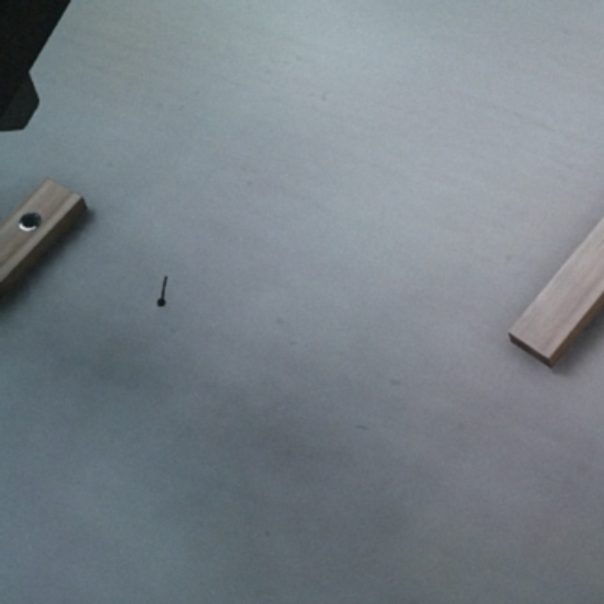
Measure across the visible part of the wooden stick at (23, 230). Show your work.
True size ≈ 1.9 cm
Edge pixels: (7, 215), (46, 251)
Size in pixels = √((46 - 7)² + (251 - 215)²) = 53 px
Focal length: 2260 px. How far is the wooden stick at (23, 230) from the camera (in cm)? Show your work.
Depth = focal length · true size / size in pixels = 2260 · 1.9 / 53 = 81.0 cm
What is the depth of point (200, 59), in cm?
81.8
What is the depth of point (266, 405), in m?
0.727
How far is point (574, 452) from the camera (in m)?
0.704
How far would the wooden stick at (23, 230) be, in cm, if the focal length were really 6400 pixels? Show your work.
Depth = focal length · true size / size in pixels = 6400 · 1.9 / 53 = 229.4 cm
